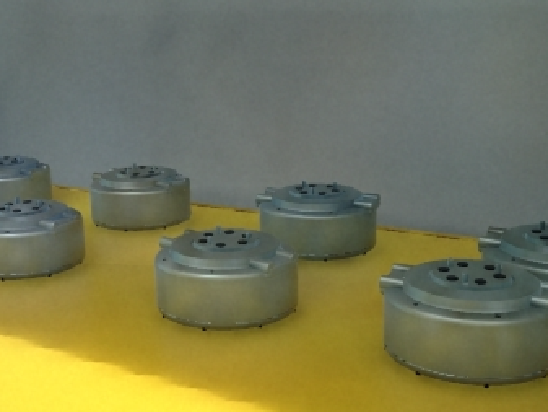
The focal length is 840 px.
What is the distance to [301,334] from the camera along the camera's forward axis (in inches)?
20.39

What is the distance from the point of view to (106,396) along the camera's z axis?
1.434 feet

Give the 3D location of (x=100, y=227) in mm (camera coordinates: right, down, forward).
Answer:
(-161, 20, 763)

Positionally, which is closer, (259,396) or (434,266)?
(259,396)

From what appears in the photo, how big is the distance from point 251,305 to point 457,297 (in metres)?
0.13

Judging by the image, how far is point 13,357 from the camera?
484mm

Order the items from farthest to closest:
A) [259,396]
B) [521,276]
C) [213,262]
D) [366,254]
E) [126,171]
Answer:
[126,171]
[366,254]
[213,262]
[521,276]
[259,396]

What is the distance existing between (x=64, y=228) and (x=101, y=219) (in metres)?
0.13

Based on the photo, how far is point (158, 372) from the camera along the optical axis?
46.6 centimetres

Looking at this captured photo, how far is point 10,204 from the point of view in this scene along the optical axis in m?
0.65

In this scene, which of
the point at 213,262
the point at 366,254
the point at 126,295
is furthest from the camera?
the point at 366,254

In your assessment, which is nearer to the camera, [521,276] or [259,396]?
[259,396]

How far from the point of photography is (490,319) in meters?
0.44

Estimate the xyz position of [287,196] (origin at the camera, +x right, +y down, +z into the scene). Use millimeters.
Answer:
(10, -8, 679)

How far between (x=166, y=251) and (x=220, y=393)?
141mm

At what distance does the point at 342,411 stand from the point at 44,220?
299mm

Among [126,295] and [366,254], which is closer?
[126,295]

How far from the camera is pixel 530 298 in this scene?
1.502ft

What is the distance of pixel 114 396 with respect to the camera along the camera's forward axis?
437 mm

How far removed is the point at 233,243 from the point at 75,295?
0.13 metres

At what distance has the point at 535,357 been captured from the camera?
1.480 ft

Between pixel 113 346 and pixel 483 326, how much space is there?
0.21 metres

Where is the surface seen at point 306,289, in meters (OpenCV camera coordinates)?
(0.022, 0.058, 0.597)
